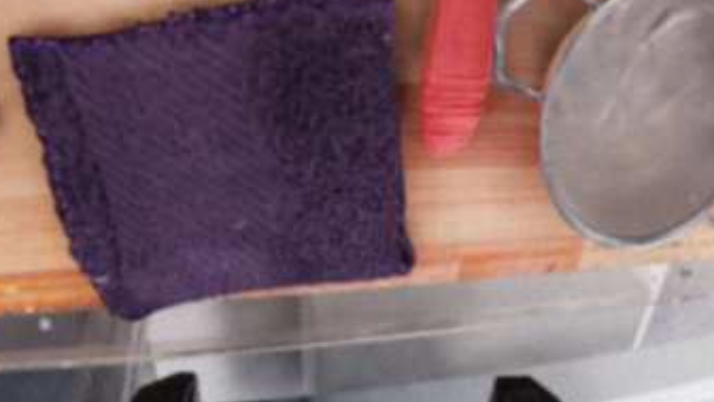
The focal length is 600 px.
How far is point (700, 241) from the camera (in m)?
0.236
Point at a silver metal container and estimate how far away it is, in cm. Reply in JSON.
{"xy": [691, 81], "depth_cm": 18.5}
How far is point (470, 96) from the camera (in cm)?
17.3
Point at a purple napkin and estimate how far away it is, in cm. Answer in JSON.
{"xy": [168, 162], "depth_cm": 17.7}
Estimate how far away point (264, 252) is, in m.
0.198
